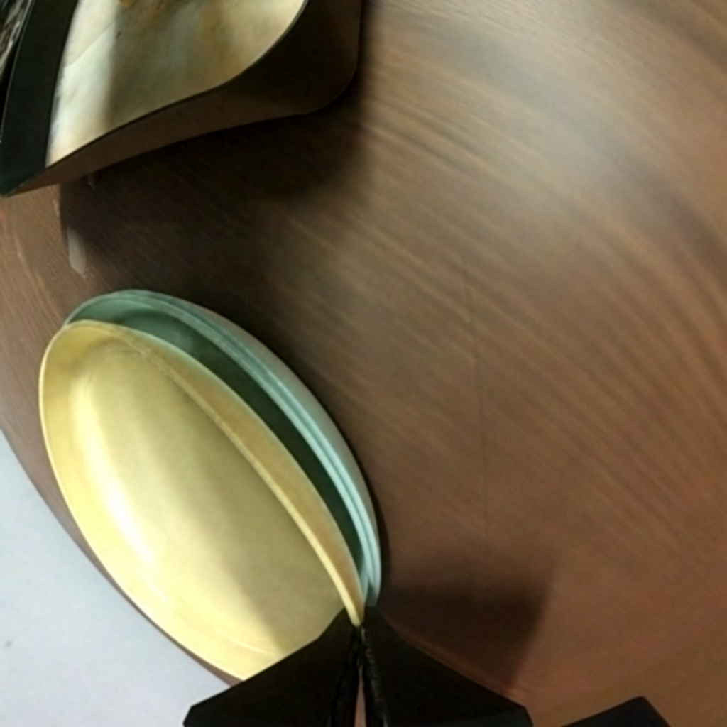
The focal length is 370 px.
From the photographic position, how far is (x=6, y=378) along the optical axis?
264mm

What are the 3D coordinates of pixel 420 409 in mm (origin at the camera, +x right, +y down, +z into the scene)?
(17, 14, 109)

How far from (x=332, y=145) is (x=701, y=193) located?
0.11 metres

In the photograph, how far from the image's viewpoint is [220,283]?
12.1 cm

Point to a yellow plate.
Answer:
[187, 520]

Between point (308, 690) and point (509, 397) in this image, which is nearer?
point (308, 690)

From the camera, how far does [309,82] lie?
2.65 inches

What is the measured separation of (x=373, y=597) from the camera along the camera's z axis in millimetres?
111

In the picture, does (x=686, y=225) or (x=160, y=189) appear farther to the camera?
(x=160, y=189)

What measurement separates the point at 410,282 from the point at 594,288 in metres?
0.05

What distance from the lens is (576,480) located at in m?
0.10

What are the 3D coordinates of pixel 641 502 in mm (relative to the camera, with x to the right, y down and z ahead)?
(92, 46, 91)

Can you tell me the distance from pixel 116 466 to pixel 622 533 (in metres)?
0.21

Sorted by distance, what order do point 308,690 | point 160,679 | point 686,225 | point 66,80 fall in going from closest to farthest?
point 308,690, point 686,225, point 66,80, point 160,679

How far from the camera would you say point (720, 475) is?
0.253 ft

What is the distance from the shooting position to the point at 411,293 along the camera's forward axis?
3.91 inches

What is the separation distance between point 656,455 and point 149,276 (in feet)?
0.65

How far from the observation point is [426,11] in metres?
0.07
